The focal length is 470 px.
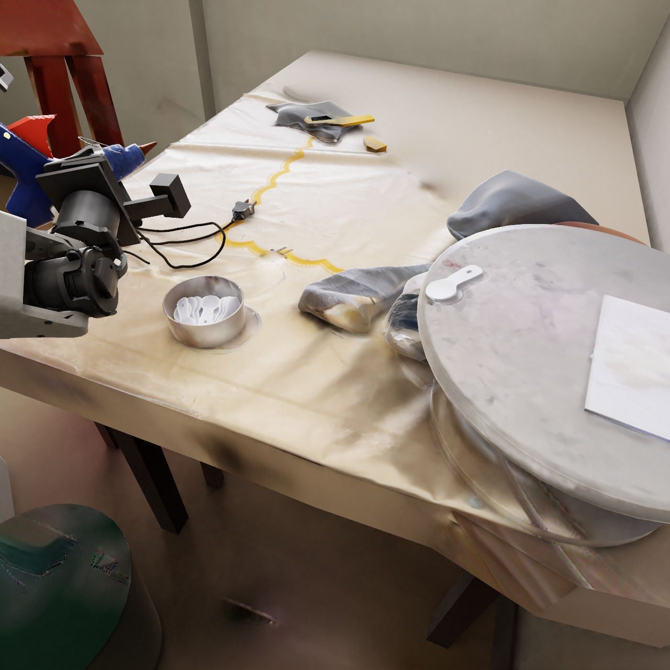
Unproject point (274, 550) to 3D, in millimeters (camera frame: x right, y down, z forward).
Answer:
(-152, 539, 1185)

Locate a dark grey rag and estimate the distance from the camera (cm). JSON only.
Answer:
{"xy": [292, 112], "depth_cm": 106.2}

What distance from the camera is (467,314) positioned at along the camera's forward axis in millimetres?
433

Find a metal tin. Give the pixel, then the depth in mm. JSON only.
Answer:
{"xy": [215, 282], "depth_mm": 631}

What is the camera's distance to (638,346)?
412 millimetres

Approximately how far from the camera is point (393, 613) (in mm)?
1101

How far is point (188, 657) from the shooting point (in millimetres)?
1022

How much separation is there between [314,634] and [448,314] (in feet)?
3.105

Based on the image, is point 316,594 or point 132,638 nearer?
point 132,638

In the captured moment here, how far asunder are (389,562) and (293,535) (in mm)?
249

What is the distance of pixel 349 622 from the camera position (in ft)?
3.554

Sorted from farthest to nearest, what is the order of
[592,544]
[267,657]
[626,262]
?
[267,657] → [626,262] → [592,544]

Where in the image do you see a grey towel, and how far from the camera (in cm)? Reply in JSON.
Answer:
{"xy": [328, 298], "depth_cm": 58.7}

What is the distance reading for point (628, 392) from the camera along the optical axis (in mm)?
375

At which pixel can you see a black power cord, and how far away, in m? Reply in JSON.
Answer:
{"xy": [199, 264], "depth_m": 0.696}

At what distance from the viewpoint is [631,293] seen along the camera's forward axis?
0.467m

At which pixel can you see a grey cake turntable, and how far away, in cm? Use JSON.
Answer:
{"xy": [591, 476], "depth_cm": 32.5}

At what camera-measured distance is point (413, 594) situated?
1131 millimetres

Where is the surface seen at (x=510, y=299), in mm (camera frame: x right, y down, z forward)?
(167, -34, 452)

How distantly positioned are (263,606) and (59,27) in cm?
130.5

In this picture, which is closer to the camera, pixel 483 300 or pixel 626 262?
pixel 483 300

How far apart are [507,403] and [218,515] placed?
106.4 cm
